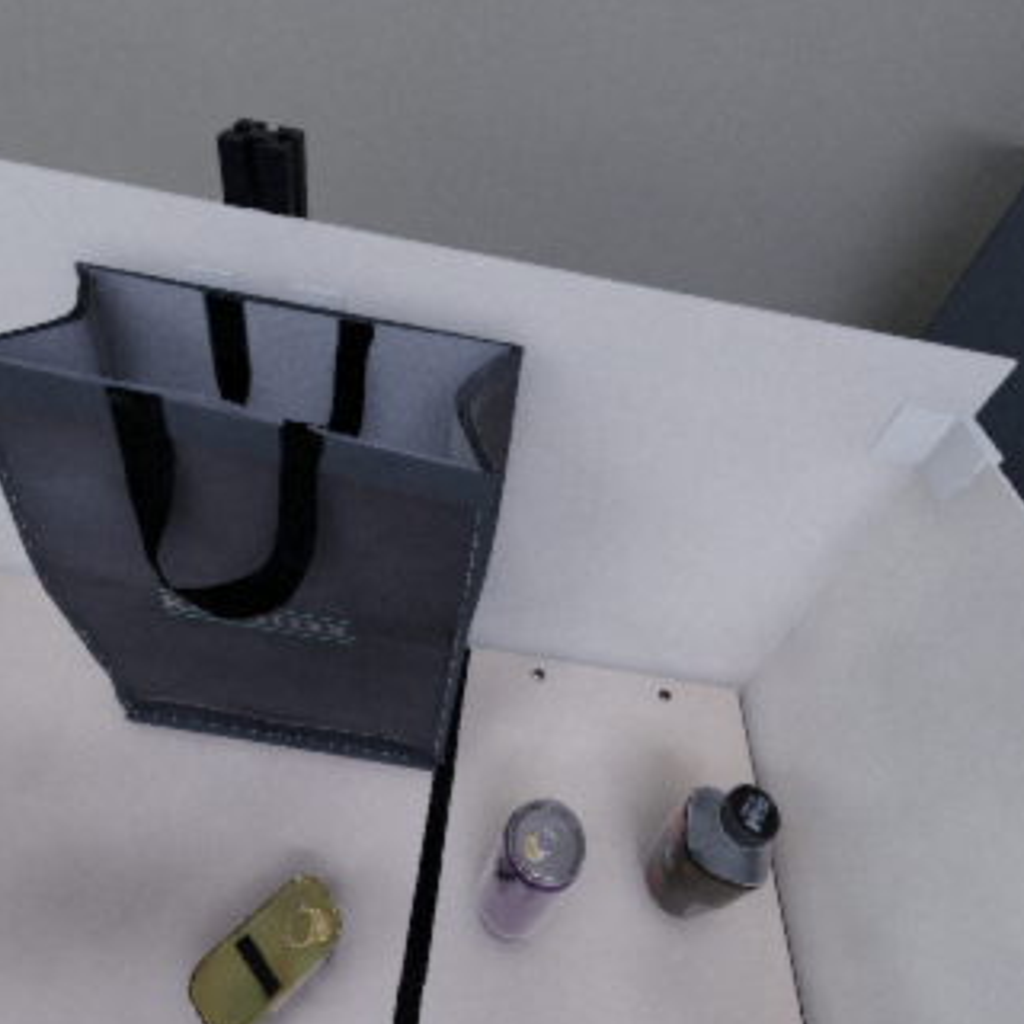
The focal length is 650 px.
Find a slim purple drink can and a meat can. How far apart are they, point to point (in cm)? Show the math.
Slim purple drink can: at (526, 846), depth ≈ 43.8 cm
Meat can: at (280, 971), depth ≈ 45.0 cm
Gap across the image ≈ 19.4 cm
Depth gap = 45.0 − 43.8 = 1.2 cm
Straight-line distance = √(gap across the image² + depth gap²) = √(19.4² + 1.2²) = 19.4 cm
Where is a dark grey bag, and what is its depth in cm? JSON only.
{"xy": [331, 606], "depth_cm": 44.9}
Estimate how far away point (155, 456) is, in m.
0.36
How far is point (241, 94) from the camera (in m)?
1.14
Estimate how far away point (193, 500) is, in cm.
38.7
